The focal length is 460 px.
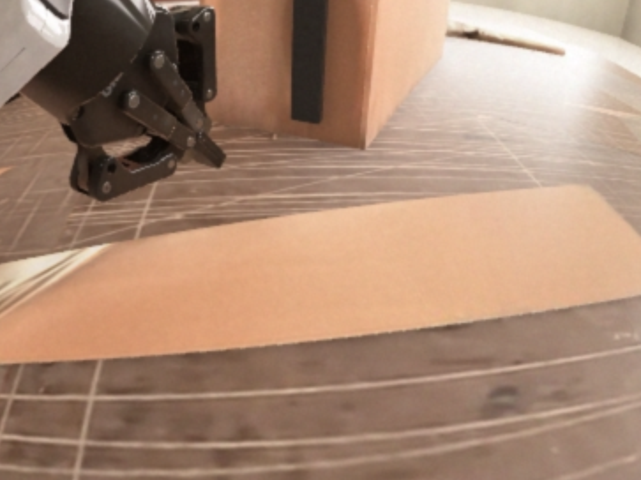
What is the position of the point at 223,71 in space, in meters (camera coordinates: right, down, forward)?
(-0.101, -0.174, 0.451)

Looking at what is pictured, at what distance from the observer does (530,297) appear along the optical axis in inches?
10.99

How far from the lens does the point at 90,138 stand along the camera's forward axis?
8.00 inches

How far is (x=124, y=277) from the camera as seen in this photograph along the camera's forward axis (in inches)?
10.97

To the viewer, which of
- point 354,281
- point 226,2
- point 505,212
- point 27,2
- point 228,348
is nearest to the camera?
point 27,2

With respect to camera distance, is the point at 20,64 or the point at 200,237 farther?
the point at 200,237

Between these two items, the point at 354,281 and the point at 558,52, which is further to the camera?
the point at 558,52

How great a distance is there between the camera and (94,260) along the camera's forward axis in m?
0.29

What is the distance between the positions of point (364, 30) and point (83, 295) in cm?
30.6

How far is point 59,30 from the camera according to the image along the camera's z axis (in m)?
0.10

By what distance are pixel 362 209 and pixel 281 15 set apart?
0.20 meters

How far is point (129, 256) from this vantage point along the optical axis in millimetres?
296

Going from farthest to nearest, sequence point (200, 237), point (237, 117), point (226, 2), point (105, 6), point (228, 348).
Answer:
point (237, 117) → point (226, 2) → point (200, 237) → point (228, 348) → point (105, 6)

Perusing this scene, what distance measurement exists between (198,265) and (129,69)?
0.13m

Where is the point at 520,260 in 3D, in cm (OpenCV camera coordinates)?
(14.3, 1.3, 31.1)

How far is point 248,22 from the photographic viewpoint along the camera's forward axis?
16.17 inches

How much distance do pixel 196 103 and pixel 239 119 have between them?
0.22 meters

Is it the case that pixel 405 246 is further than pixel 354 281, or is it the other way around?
pixel 405 246

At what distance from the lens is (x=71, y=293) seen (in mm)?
264

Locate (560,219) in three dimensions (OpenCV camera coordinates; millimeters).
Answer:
(205, -20, 362)

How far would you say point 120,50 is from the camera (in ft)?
0.56

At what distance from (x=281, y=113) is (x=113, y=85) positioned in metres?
0.26

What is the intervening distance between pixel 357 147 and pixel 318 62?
0.09 meters
